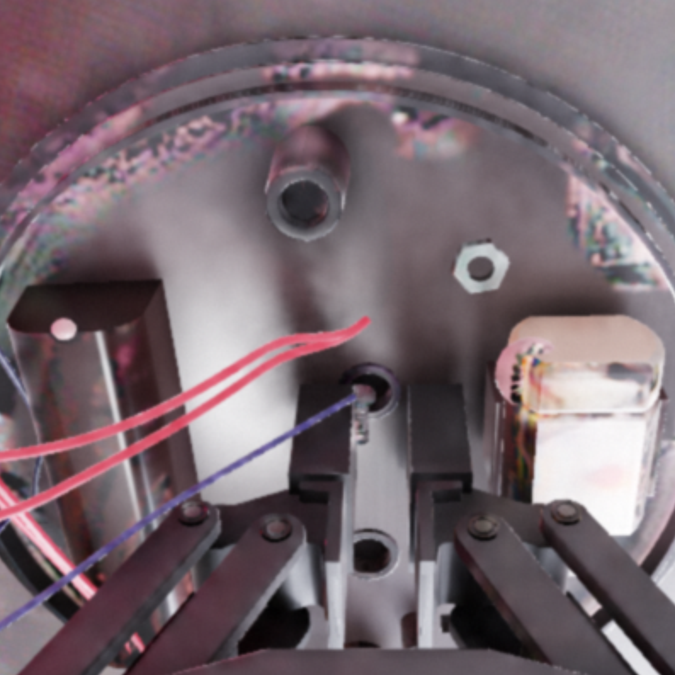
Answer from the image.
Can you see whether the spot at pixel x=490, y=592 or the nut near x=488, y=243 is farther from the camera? The nut near x=488, y=243
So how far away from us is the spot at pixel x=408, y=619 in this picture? 15.7 centimetres
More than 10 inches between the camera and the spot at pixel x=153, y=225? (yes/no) No
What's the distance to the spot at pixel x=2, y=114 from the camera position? 12.6 centimetres
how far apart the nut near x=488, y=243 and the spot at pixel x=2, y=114 6.5 centimetres
